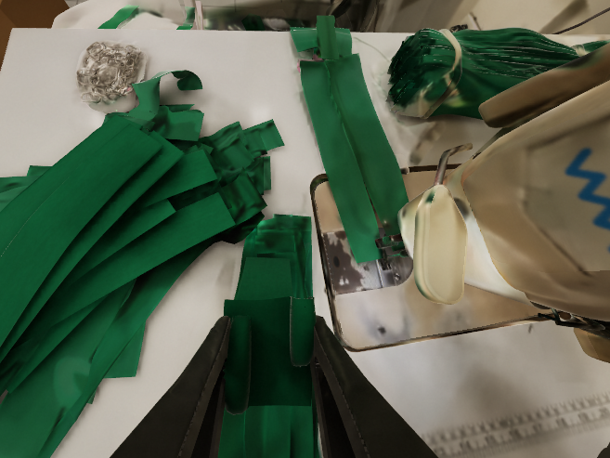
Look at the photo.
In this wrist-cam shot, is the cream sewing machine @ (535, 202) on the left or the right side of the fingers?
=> right
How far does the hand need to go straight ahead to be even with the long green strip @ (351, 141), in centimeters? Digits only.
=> 21.1
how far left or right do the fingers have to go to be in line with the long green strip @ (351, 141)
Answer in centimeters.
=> 10.1 to the right
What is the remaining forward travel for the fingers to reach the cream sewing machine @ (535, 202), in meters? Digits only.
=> 0.013
